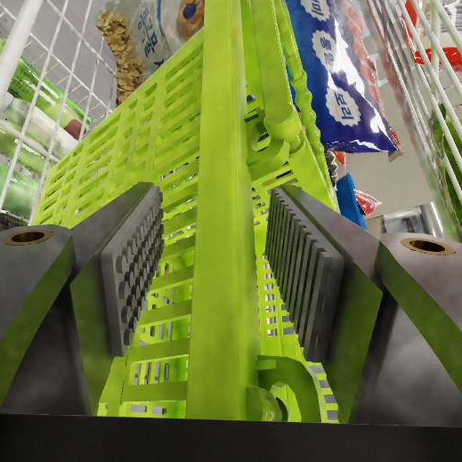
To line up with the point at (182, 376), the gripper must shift left.
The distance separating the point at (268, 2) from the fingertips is 9.5 centimeters.
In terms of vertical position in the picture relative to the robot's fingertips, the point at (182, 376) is further down.
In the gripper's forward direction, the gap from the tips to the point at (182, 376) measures 15.2 centimeters.
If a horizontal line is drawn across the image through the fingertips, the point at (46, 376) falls below it.
